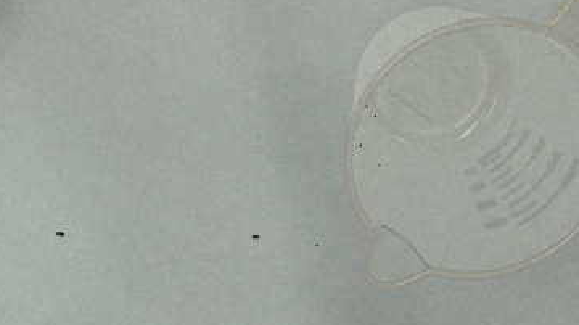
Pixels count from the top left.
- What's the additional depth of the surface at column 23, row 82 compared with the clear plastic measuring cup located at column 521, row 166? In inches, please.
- 1.8 inches
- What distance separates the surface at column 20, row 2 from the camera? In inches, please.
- 9.1 inches
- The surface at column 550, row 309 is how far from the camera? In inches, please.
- 10.8 inches
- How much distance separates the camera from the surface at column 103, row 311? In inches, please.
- 11.4 inches
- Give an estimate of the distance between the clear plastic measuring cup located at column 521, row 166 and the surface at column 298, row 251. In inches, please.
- 4.6 inches
